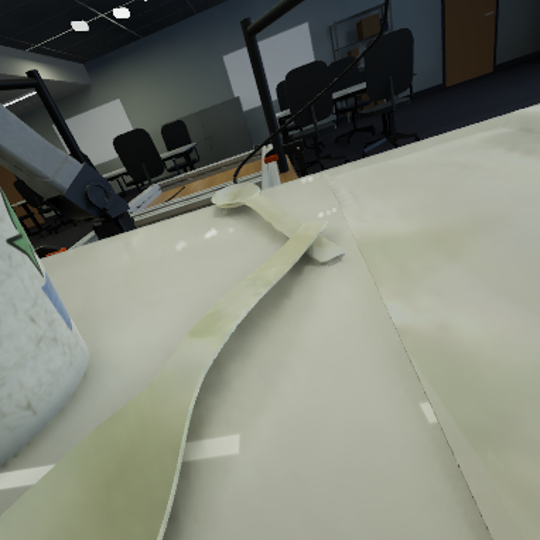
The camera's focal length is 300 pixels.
(1) What's the straight distance from the spot at pixel column 37, row 311 over to the cream spoon at column 62, row 539? No need to be exact.
Solution: ~5 centimetres
(2) What's the straight distance from the spot at pixel column 407, row 280 over to the spot at pixel column 266, row 272? No need to be exact.
Solution: ~4 centimetres
(3) What's the straight distance from the spot at pixel column 484, row 208 over to the spot at pixel column 330, row 183? No need to be exact.
Solution: ~9 centimetres
(4) What's the straight distance from the spot at pixel column 472, row 241 over to the spot at pixel column 236, row 194? No need to be exact.
Solution: ~16 centimetres
(5) quick q: the spot at pixel column 407, row 280 farther from cam than the cream spoon at column 62, row 539? Reply YES or NO.
Solution: YES
(6) Which is further into the scene, the spot at pixel column 330, row 183 or the spot at pixel column 266, row 272?
Solution: the spot at pixel column 330, row 183
(7) Is the camera more than 18 centimetres away from the spot at pixel column 472, row 241? Reply YES or NO.
Solution: NO
(8) Is the spot at pixel column 484, row 208 less than 30 centimetres away from where the picture was taken? Reply YES or NO.
Solution: YES
